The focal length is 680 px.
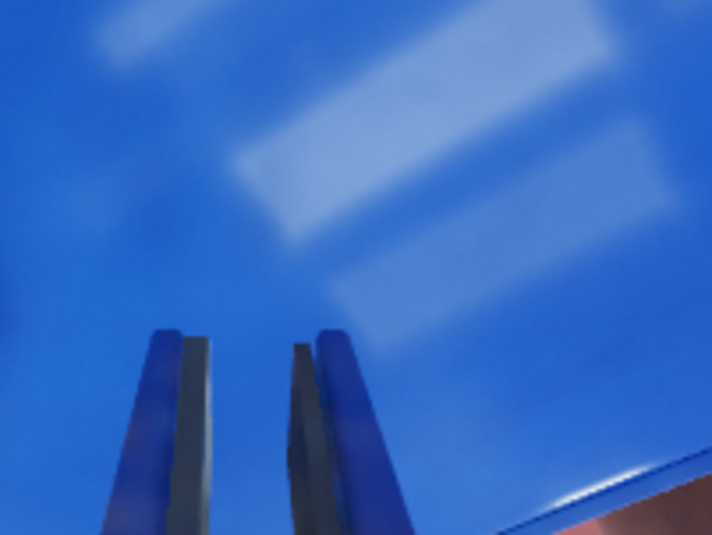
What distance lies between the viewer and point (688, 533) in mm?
360

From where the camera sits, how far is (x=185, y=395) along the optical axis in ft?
0.23

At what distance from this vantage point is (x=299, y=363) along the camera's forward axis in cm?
7.9

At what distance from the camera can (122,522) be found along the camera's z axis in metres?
0.06

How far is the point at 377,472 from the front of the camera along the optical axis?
0.07m

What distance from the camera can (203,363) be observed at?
0.07 metres
